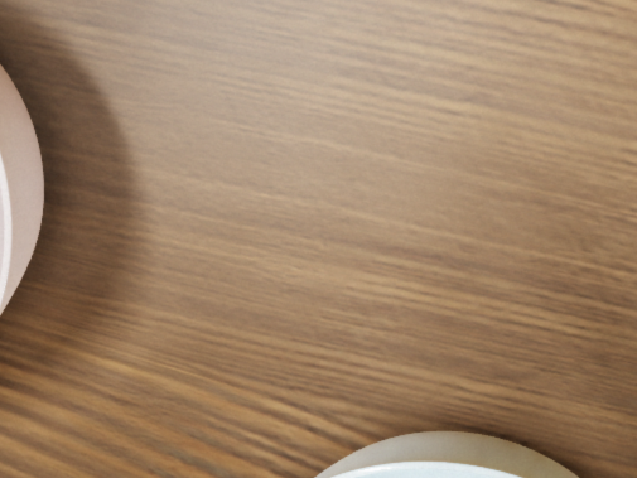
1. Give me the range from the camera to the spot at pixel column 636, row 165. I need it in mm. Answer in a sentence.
The spot at pixel column 636, row 165 sits 269 mm from the camera.
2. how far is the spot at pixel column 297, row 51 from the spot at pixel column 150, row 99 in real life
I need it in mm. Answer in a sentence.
Between the spot at pixel column 150, row 99 and the spot at pixel column 297, row 51, the distance is 41 mm.
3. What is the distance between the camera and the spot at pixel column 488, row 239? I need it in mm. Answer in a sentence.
The distance from the camera to the spot at pixel column 488, row 239 is 280 mm.
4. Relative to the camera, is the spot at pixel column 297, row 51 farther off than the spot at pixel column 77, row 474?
no
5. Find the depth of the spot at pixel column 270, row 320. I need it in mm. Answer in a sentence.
The estimated depth of the spot at pixel column 270, row 320 from the camera is 296 mm.
